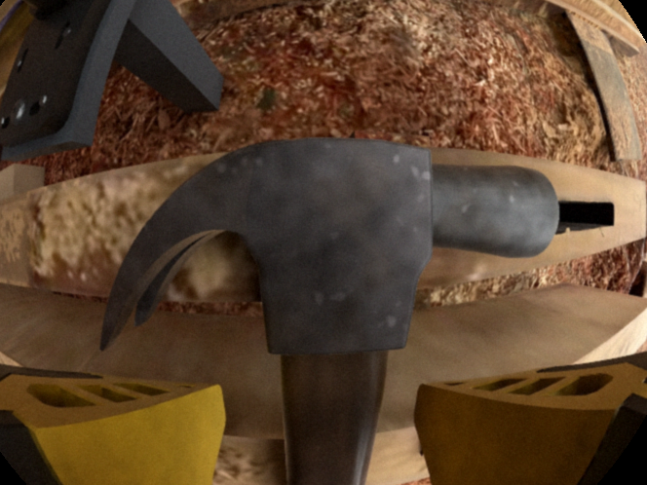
Distance from the claw tips to the surface at (x=251, y=379) is estimated at 7.2 centimetres.
Relative to the gripper, the surface at (x=429, y=51) is on the right.
Depth-wise, along the approach, the surface at (x=429, y=51) lies in front of the fingers by 16.5 centimetres.
